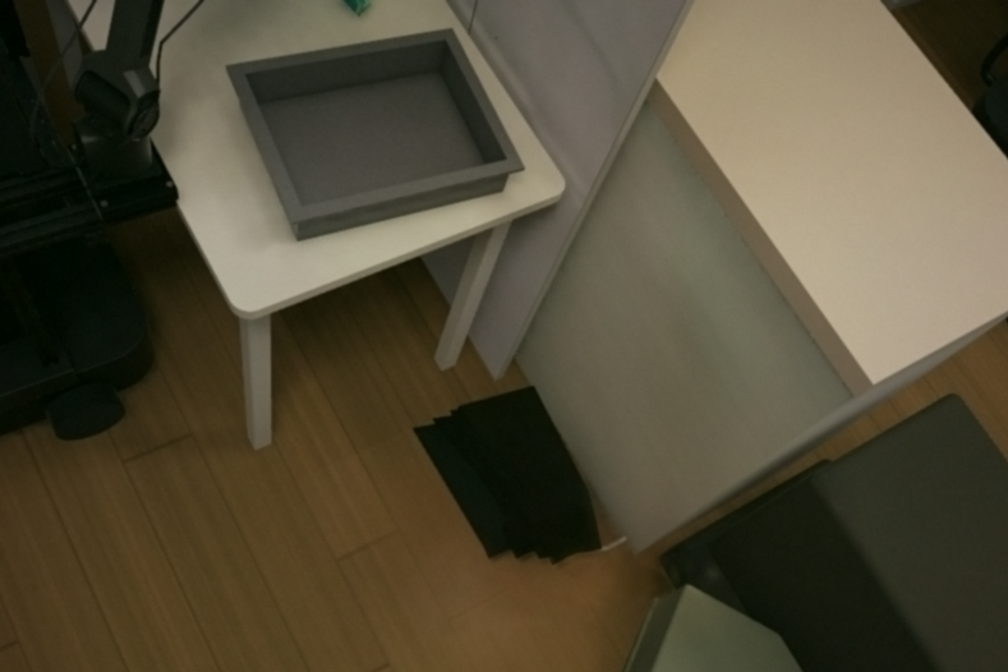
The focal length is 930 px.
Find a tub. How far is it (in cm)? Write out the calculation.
Pixel: (323, 109)
Opposite edges: (259, 154), (489, 98)
Size in the image = sqrt((489 - 259)**2 + (154 - 98)**2) = 237 px
True size ~ 38.4 cm
Distance = focal length * true size / size in the image = 930 * 38.4 / 237 = 150.7 cm
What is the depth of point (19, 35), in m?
1.402
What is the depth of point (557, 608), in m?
2.070
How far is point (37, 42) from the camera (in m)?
2.321
